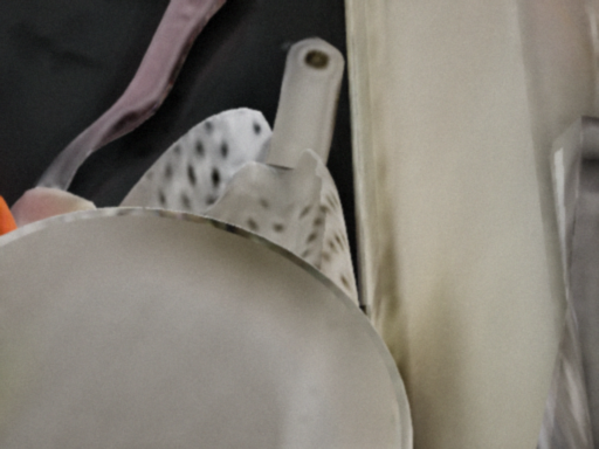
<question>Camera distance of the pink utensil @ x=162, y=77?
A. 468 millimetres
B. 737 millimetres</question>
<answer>B. 737 millimetres</answer>
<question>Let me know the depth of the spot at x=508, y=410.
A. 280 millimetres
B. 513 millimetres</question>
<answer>B. 513 millimetres</answer>
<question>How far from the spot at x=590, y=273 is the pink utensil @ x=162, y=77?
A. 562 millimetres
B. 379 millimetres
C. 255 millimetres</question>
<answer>C. 255 millimetres</answer>
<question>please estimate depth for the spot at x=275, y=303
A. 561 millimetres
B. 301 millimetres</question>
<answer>A. 561 millimetres</answer>
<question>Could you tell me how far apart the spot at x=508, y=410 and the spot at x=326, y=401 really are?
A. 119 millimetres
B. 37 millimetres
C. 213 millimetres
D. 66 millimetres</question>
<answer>D. 66 millimetres</answer>
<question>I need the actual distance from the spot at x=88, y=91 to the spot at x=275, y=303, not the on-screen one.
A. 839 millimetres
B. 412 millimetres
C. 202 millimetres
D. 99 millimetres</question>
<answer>C. 202 millimetres</answer>
